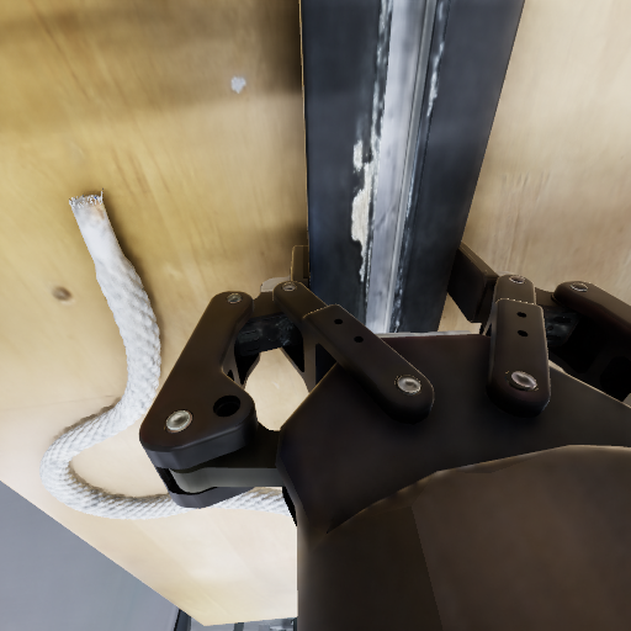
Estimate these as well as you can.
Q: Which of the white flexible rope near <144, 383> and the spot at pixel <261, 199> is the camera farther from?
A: the white flexible rope near <144, 383>
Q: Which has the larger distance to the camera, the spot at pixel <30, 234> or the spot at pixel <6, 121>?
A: the spot at pixel <30, 234>
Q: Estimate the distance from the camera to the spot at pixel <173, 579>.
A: about 42.9 cm
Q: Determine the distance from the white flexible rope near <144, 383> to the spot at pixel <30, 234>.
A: about 9.2 cm
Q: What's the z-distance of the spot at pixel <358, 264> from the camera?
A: about 14.4 cm
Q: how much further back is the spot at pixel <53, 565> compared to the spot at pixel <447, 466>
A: about 43.8 cm
